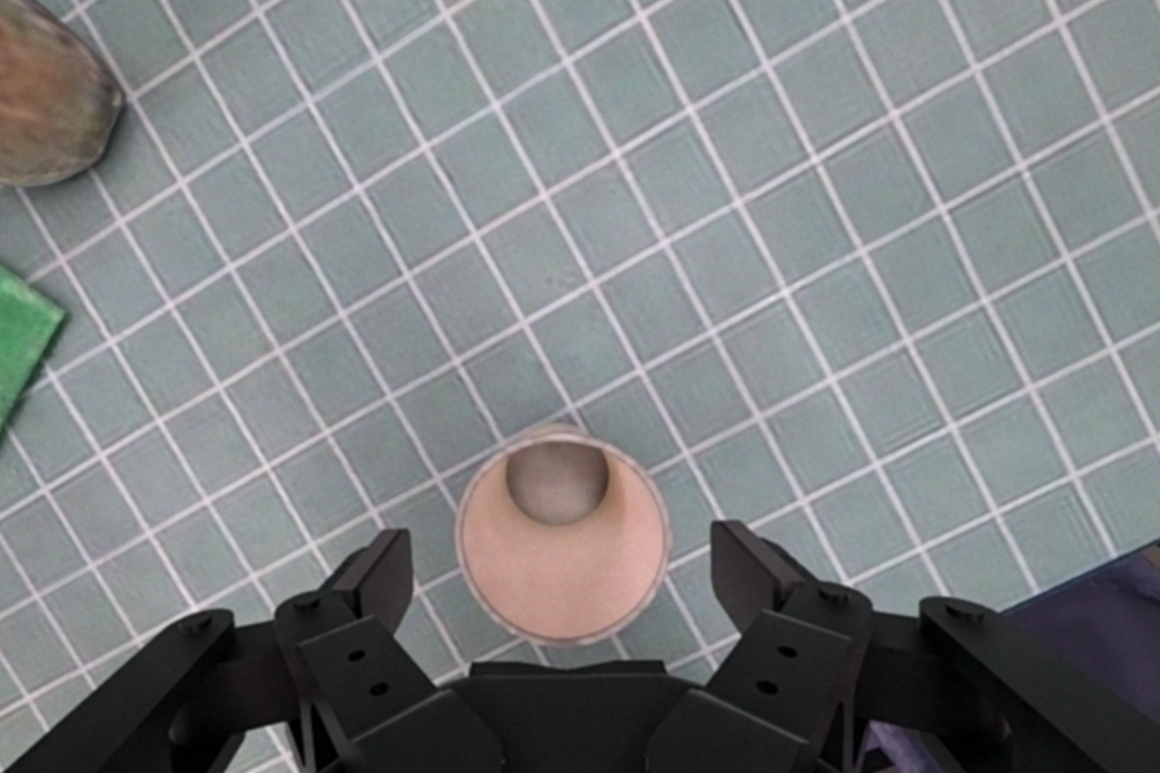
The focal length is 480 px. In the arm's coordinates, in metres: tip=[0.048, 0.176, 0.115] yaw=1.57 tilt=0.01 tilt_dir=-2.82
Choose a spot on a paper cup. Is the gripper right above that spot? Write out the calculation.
Paper cup: at (590, 509)
Going straight down, the gripper lands at: (554, 469)
Error right in the picture: about 0.016 m
Error up in the picture: about -0.020 m
Picture right, in the arm's axes = (cos(yaw), sin(yaw)) = (cos(1.57), sin(1.57)) = (0.001, 1.000)
Picture up, in the arm's axes = (-sin(yaw), cos(yaw)) = (-1.000, 0.001)
Move = error right * picture right + error up * picture up = 0.016 * (0.001, 1.000) + (-0.020) * (-1.000, 0.001) = (0.020, 0.016) m
Target = tip + move = (0.048, 0.176) + (0.020, 0.016) = (0.068, 0.192) m
Distance to move = sqrt(0.020^2 + 0.016^2) = 0.026 m
Lined up (within 0.02 m)? 0.026 >= 0.02, so no
